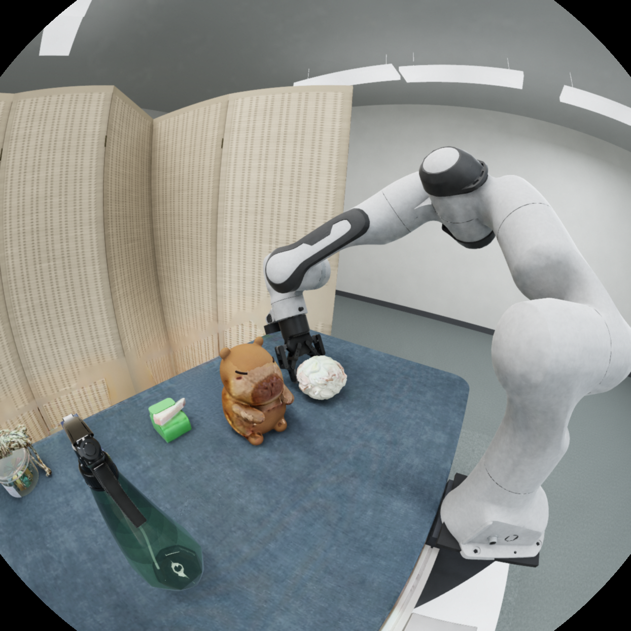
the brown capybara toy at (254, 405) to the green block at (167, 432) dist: 0.19 metres.
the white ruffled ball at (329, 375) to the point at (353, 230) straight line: 0.33 metres.
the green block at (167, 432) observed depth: 0.45 metres.
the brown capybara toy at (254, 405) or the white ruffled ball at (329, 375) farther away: The white ruffled ball.
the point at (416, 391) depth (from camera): 0.71 metres.
